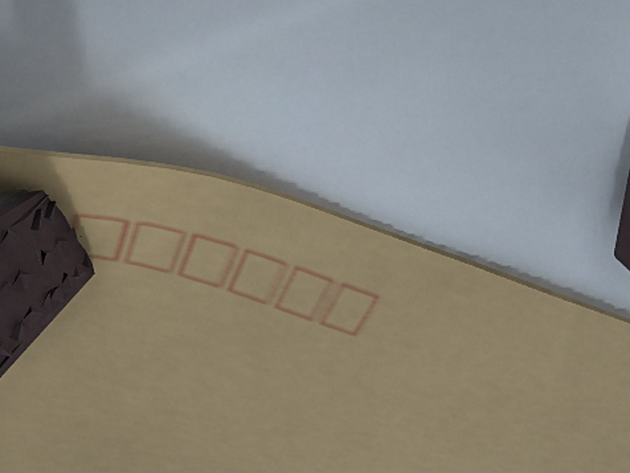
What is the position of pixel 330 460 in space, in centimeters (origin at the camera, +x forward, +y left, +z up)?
(13.5, -0.4, -5.5)

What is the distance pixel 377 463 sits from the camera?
0.444 ft

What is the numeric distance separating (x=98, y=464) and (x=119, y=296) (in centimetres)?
4.9

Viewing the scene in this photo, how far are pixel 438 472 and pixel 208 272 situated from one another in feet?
0.256

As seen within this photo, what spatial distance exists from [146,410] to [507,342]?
81mm

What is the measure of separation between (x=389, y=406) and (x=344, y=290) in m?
0.033

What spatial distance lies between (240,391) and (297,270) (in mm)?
34

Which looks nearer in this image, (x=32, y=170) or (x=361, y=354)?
(x=32, y=170)

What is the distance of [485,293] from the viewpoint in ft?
0.364

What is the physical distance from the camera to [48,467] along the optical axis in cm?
12.9

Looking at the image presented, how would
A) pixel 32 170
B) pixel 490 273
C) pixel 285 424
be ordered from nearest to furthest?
pixel 32 170
pixel 490 273
pixel 285 424

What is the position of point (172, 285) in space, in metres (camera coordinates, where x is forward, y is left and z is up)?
(0.110, 0.028, -0.010)

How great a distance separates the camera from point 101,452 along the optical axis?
130 mm

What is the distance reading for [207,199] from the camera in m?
0.099

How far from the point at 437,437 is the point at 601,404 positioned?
0.038 meters

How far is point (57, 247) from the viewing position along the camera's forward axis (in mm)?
91

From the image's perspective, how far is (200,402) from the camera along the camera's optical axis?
126mm

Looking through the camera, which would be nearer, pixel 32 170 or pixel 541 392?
pixel 32 170

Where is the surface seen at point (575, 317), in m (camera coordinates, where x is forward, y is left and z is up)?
(0.113, -0.053, -0.017)

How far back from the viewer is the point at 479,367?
0.121 meters

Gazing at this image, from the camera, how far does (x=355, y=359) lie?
120 millimetres

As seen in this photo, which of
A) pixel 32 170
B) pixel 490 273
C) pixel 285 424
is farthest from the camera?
pixel 285 424
